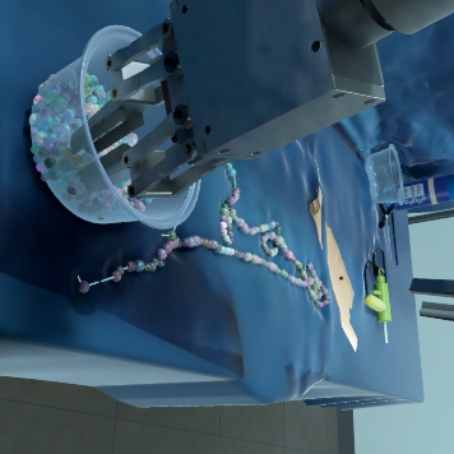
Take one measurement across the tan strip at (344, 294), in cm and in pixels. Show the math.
True span ≈ 23.5 cm
Edges: (326, 222), (357, 346)
Span in pixels = sqrt((357 - 326)^2 + (346 - 222)^2) = 128 px
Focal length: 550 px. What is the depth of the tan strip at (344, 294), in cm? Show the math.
Distance from the camera = focal length * true span / span in pixels = 550 * 23.5 / 128 = 101.0 cm
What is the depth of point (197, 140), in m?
0.271
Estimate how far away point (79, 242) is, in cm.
39.5
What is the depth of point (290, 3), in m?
0.222
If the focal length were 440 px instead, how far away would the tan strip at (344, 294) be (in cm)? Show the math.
Distance from the camera = focal length * true span / span in pixels = 440 * 23.5 / 128 = 80.8 cm
